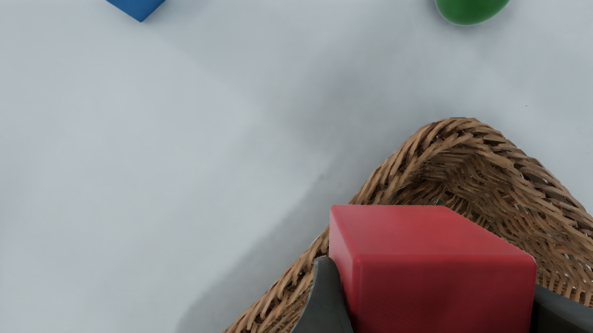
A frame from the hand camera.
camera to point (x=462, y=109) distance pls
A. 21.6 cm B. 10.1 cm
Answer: A
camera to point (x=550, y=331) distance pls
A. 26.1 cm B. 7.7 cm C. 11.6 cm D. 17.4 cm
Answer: B
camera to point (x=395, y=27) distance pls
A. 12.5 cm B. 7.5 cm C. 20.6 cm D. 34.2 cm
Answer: C
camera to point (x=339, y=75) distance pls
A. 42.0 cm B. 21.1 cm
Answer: B
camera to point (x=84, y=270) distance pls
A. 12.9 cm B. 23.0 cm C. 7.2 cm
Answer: B
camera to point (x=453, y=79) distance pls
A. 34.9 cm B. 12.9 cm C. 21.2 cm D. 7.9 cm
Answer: C
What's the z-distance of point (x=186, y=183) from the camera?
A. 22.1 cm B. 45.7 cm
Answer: A
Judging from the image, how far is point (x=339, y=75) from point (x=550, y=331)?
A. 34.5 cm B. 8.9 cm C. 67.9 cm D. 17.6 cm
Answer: D
